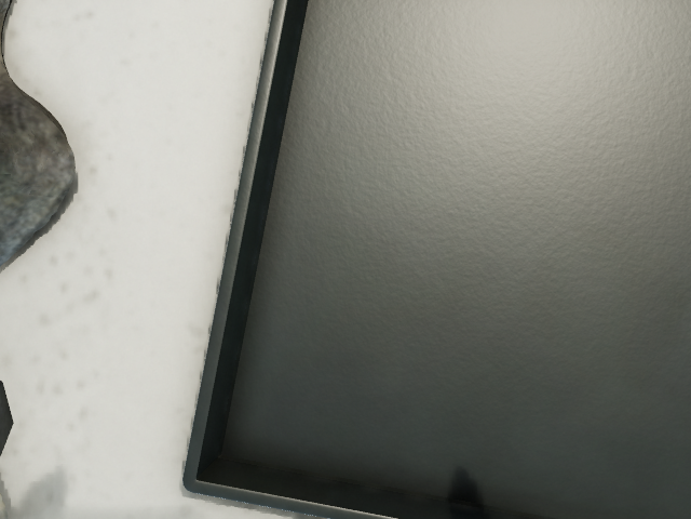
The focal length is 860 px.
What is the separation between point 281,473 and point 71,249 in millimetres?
80

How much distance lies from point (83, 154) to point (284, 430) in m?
0.089

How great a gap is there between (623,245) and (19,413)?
0.533ft

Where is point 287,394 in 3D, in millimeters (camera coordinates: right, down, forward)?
(-15, 34, 220)

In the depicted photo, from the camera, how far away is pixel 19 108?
0.685 feet

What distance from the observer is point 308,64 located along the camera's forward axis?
219mm

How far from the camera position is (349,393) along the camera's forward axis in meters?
0.220

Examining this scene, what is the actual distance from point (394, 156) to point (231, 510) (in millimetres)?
102

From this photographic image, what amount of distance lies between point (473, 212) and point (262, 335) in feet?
0.205

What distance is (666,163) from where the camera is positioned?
21.9cm

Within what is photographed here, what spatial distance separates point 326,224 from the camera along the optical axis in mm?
219

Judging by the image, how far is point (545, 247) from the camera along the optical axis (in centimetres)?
21.9

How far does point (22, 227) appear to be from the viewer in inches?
8.54

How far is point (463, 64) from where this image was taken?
21.9 centimetres

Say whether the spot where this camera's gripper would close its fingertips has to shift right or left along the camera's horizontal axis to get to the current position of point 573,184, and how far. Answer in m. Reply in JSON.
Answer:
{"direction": "right", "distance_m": 0.057}

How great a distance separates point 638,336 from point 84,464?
148 mm

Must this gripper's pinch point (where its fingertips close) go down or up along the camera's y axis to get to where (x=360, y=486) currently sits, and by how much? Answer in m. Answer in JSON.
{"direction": "down", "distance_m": 0.038}

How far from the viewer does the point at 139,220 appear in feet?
0.736

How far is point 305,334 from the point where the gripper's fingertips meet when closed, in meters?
0.110

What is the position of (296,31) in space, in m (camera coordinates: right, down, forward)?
(-0.012, -0.057, 0.216)

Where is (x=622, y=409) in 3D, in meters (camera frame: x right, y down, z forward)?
(0.071, 0.038, 0.219)

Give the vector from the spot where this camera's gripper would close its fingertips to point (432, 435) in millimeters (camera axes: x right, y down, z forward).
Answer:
(21, 25, 109)
